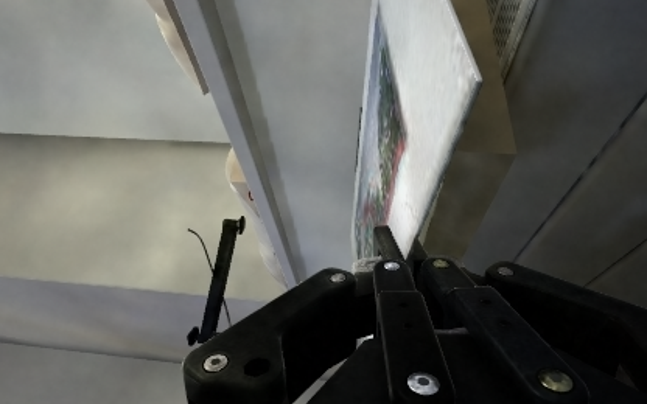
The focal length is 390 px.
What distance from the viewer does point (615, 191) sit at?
0.222m

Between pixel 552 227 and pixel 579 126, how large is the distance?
0.317 ft

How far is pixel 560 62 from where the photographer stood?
159 millimetres

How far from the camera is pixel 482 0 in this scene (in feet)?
0.615

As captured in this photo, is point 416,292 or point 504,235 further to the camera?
point 504,235

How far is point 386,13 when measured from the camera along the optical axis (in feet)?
0.490

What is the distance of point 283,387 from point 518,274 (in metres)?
0.080

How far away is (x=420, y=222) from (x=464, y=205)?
67 millimetres

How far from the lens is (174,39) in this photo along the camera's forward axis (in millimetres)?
360

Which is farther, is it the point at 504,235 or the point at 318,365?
the point at 504,235

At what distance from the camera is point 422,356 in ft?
0.266

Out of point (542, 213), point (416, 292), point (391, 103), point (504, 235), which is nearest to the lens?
point (416, 292)

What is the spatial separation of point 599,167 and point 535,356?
0.172 metres

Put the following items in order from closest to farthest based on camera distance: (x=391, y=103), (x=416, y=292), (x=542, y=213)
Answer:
(x=416, y=292)
(x=391, y=103)
(x=542, y=213)

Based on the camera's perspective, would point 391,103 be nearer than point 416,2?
No

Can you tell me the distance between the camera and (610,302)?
10.5cm

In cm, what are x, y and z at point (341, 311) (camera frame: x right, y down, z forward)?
(0.6, 3.4, 11.9)

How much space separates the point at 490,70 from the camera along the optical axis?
0.163 metres

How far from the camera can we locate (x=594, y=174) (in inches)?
8.37

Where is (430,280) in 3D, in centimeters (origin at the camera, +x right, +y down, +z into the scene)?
(3.3, 2.4, 12.1)

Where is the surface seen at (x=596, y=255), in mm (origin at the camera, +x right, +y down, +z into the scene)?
(199, 39, 284)

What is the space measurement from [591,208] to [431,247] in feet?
0.362

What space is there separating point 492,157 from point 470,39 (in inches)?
2.62
